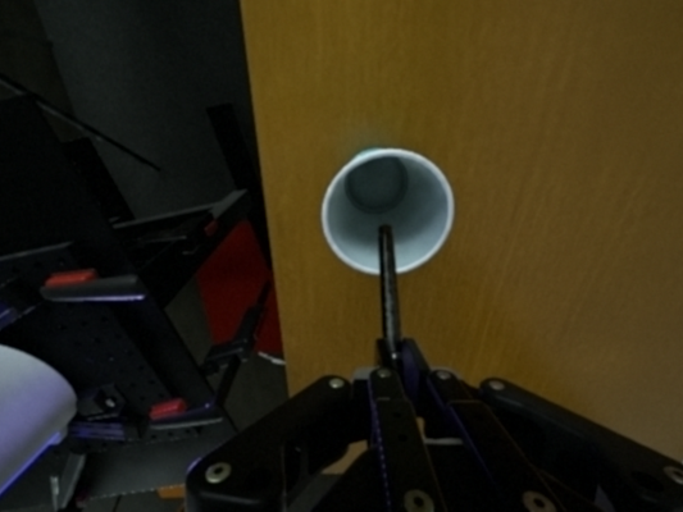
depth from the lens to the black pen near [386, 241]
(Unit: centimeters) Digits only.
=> 19.7
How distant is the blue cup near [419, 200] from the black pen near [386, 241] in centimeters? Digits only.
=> 10.9
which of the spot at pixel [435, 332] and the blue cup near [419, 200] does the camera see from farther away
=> spot at pixel [435, 332]
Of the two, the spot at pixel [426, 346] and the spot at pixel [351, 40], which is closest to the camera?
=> spot at pixel [351, 40]
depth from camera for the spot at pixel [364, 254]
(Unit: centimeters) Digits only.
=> 26.4
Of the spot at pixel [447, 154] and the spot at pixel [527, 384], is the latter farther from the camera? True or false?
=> True.
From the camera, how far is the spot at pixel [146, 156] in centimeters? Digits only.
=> 104.8
